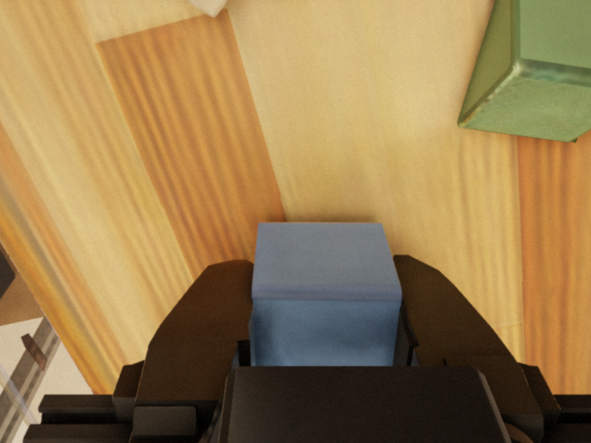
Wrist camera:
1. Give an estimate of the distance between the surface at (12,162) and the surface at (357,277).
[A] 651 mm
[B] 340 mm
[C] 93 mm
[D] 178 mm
C
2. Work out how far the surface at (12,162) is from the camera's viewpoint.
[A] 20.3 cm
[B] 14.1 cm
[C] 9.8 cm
B
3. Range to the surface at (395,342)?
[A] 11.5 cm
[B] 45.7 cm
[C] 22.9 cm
A
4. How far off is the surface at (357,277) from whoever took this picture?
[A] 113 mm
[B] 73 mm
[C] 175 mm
A
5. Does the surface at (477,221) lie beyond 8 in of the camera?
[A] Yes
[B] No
B
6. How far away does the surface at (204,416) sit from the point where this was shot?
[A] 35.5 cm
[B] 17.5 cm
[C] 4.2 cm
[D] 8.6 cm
D
